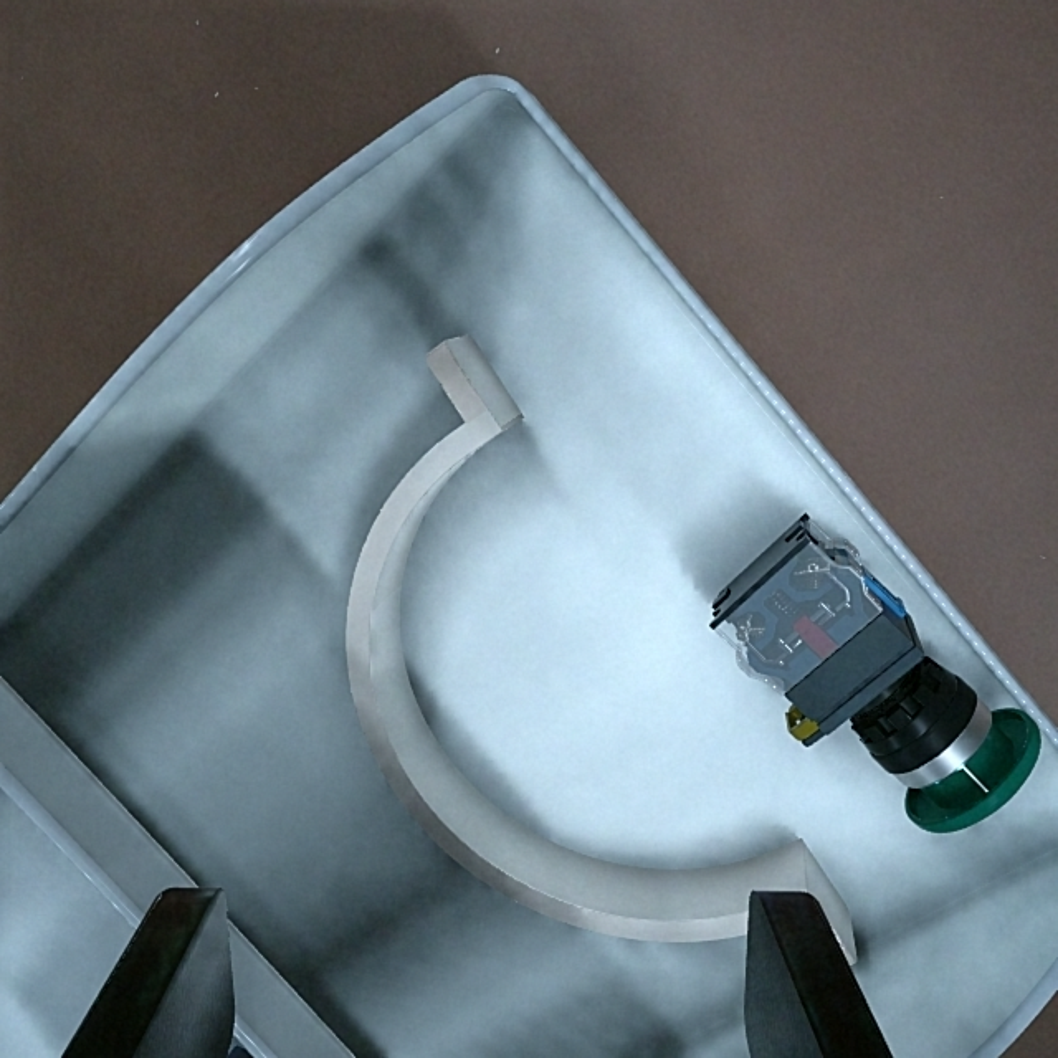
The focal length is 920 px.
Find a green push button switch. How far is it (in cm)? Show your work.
Pixel: (860, 640)
Endpoints: (747, 566), (997, 809)
Size in the image = √((997 - 747)² + (809 - 566)²) = 349 px
Real size ≈ 8.0 cm
Depth = focal length × real size / size in the image = 920 × 8.0 / 349 = 21.1 cm
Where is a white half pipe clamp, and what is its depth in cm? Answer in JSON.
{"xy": [485, 415], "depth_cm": 23.1}
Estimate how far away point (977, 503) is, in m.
0.318
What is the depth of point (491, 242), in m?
0.242
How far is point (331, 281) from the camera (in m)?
0.253
